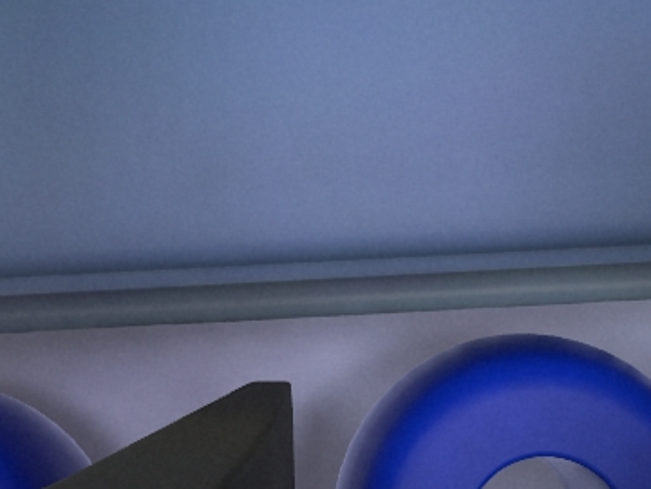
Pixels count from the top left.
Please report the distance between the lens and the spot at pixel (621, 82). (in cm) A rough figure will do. 10
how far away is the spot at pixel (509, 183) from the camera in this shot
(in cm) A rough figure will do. 10
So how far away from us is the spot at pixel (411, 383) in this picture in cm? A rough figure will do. 8
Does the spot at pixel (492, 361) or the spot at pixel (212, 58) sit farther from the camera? spot at pixel (212, 58)
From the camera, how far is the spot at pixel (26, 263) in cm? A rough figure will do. 10
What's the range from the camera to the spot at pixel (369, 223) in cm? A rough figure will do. 10
